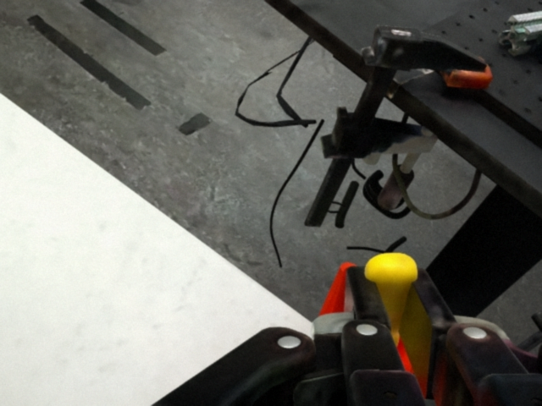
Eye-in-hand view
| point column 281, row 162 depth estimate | 59.5 in |
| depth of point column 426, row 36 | 16.3 in |
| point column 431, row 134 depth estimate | 19.6 in |
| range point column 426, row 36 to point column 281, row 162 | 43.3 in |
